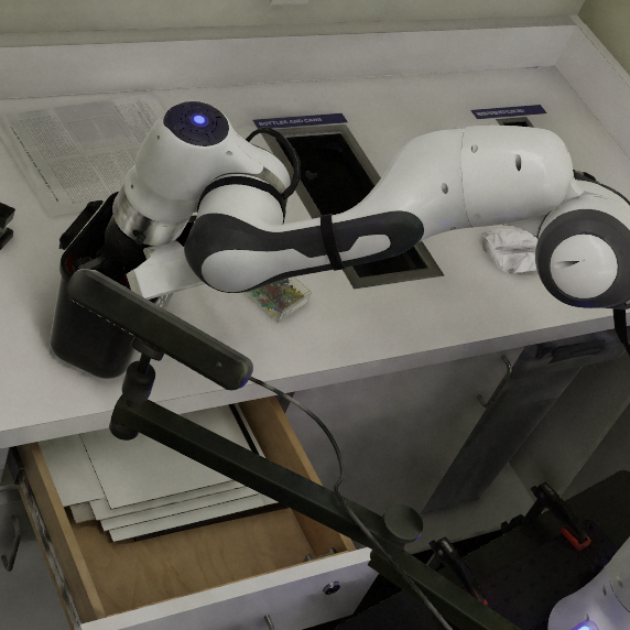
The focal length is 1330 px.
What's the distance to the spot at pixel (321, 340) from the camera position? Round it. Close to 1.9 metres.
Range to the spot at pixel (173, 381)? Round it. Its depth is about 1.8 metres.
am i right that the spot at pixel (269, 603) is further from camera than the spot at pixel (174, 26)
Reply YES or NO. NO
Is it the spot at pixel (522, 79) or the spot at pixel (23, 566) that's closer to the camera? It's the spot at pixel (23, 566).
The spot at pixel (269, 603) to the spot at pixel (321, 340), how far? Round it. I get 0.4 metres.
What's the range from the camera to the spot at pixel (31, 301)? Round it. 1.8 metres from the camera.
